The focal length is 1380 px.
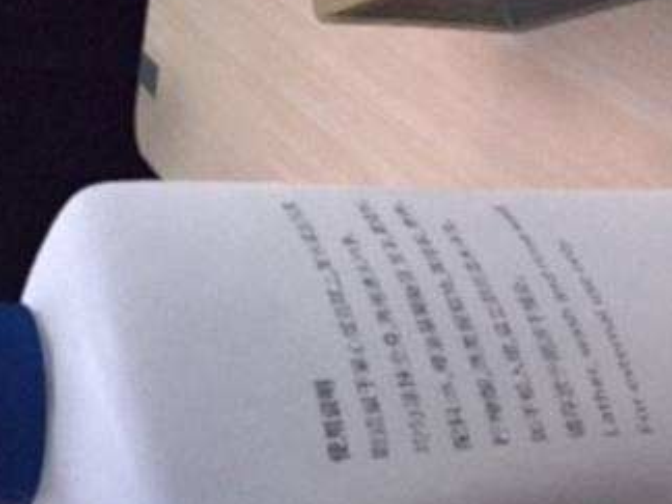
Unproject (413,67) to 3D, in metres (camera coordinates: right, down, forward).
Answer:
(0.032, -0.075, 0.560)

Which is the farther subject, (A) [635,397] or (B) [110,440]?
(A) [635,397]

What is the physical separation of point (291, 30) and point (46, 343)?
1.490 ft

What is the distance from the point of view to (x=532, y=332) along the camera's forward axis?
26.7 centimetres

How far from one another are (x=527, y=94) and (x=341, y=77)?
16.0 cm

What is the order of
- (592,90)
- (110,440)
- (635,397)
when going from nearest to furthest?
(110,440) → (635,397) → (592,90)

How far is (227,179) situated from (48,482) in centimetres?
52.9

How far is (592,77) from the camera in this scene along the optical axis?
44.5cm

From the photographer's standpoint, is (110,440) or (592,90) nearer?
(110,440)

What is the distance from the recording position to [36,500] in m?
0.25

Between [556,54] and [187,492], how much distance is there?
0.28m

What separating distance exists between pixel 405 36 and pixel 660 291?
11.80 inches

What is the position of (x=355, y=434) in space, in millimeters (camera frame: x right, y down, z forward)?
(3, 32, 241)

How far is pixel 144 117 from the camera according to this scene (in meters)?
0.91

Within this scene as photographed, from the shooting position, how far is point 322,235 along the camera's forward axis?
0.27 m

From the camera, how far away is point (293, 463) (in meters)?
0.23

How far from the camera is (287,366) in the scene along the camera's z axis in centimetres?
24.4

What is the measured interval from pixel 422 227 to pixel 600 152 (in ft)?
0.57

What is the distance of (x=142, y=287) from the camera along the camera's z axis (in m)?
0.24

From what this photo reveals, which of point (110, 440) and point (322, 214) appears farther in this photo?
point (322, 214)

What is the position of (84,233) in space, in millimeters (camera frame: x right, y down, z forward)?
(-46, -3, 258)

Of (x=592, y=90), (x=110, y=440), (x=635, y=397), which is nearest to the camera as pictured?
(x=110, y=440)

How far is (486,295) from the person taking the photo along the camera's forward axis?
0.887 feet
